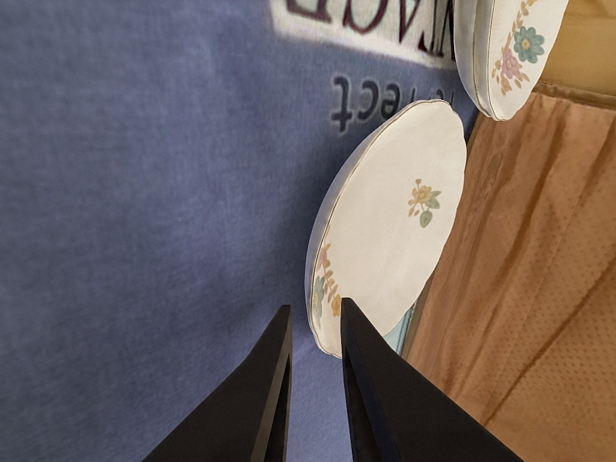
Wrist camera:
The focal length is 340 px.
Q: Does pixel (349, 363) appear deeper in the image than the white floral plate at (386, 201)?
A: No
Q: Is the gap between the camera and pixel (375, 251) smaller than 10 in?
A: Yes
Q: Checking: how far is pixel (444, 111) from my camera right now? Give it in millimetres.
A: 136 mm
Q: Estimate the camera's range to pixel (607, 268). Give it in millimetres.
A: 253 mm
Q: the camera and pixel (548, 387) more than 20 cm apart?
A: Yes
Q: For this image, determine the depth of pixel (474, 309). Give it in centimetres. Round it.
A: 32 cm
